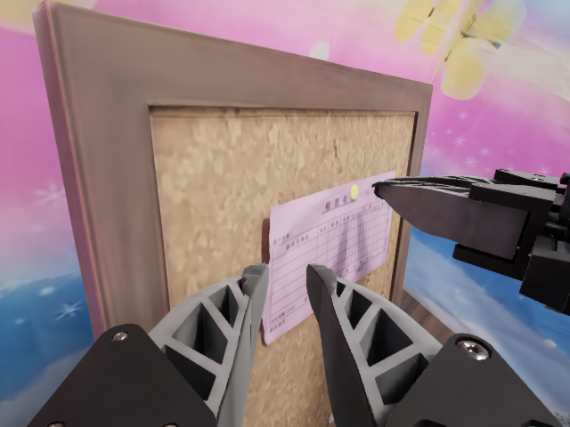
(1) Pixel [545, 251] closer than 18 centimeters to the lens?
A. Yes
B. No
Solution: A
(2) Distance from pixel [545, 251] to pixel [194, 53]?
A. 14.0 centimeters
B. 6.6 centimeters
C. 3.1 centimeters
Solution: A
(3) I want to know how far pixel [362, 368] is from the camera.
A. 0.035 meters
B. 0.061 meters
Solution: B
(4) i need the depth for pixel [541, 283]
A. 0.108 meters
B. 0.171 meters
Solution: A
